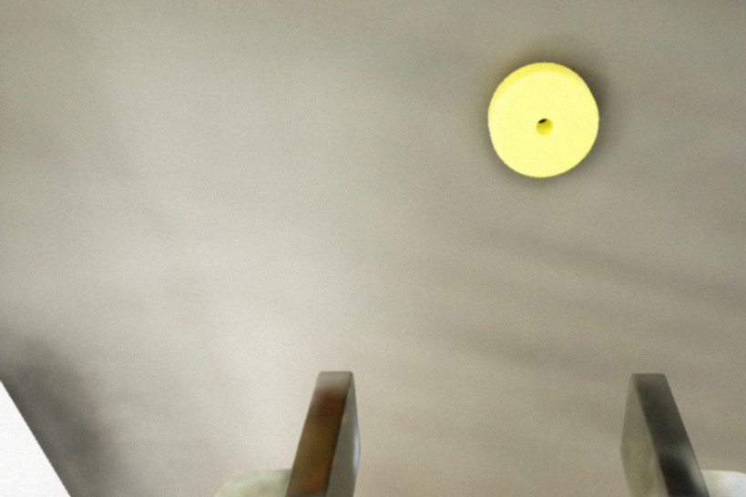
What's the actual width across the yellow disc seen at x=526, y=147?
1.3 in
